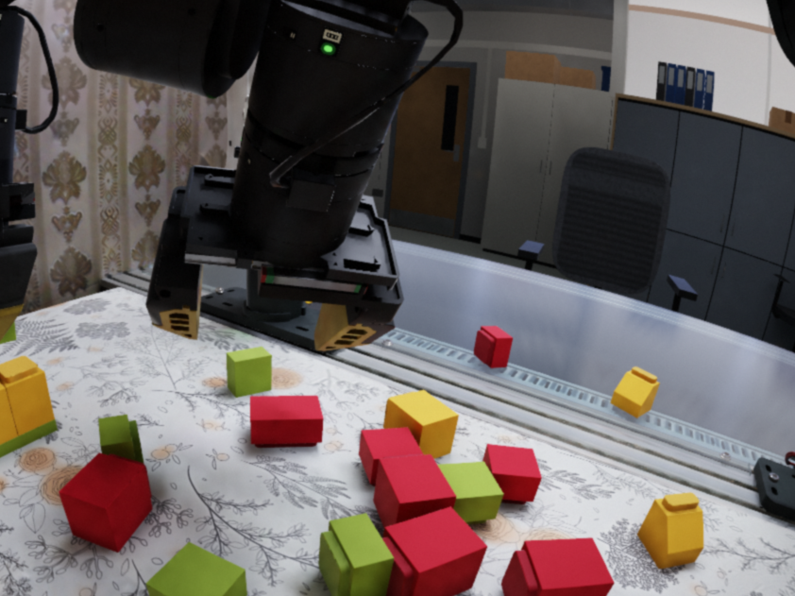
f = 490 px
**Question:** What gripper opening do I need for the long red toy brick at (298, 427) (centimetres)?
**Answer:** 4.7 centimeters

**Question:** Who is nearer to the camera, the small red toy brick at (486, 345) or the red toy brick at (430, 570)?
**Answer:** the red toy brick

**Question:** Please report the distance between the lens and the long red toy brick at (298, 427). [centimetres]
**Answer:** 31.9 centimeters

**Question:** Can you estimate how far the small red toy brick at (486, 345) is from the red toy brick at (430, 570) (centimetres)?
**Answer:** 29.9 centimeters

